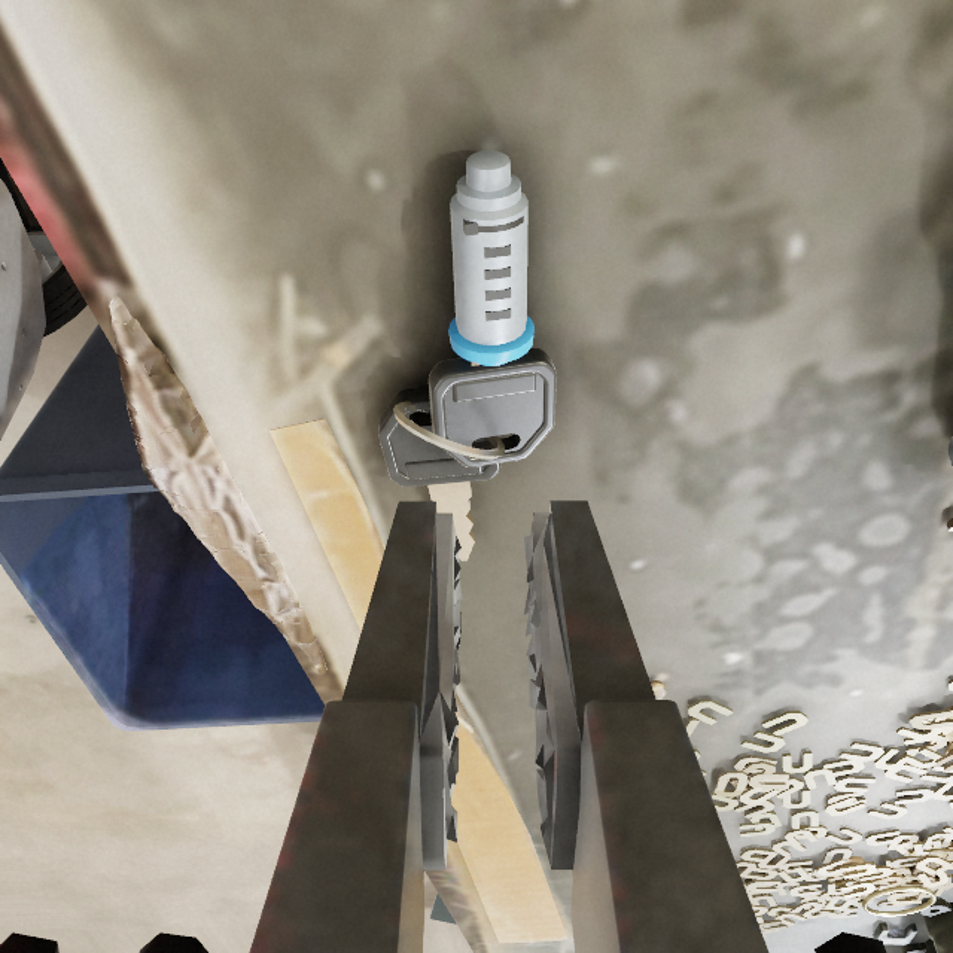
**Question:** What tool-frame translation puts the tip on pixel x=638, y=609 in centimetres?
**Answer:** right 3.9 cm; down 8.3 cm; forward 10.3 cm

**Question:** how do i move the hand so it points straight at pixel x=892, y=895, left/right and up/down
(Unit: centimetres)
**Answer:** right 15.6 cm; down 25.2 cm

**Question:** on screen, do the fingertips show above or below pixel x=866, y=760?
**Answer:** above

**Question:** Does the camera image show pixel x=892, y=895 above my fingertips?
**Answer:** no

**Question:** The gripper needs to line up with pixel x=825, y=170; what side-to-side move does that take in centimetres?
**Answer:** right 5.6 cm

